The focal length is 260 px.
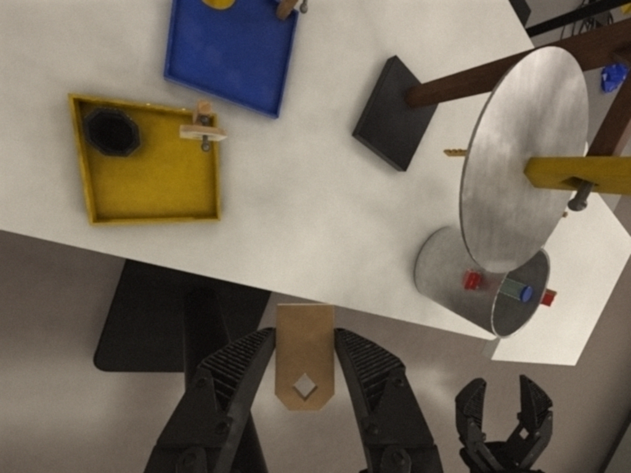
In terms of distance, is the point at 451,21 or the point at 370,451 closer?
the point at 370,451

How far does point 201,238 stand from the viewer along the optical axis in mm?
321

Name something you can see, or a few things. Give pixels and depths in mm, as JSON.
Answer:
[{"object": "test tube", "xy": [524, 292], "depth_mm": 446}, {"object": "large grey disc", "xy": [506, 157], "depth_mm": 196}, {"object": "yellow tray", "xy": [149, 181], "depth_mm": 275}]

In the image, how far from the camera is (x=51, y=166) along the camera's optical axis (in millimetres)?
245

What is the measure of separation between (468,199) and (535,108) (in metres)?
0.091

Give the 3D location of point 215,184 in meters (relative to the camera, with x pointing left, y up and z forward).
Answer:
(0.117, 0.061, 0.304)

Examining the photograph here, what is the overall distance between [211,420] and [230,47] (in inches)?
12.96

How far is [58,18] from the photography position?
0.734ft

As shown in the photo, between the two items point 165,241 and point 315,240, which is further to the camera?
point 315,240

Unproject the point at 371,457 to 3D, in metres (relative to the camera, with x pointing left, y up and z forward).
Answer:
(-0.018, -0.073, 0.086)

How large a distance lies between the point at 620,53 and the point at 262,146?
0.324 meters

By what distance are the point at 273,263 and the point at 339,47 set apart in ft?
0.987

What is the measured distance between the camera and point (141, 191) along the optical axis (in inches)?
10.80

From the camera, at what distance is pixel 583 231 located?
2.780ft

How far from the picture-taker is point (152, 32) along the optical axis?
0.253 metres

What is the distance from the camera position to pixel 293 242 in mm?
380

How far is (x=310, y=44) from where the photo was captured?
1.055 ft

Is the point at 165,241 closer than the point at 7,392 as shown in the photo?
Yes
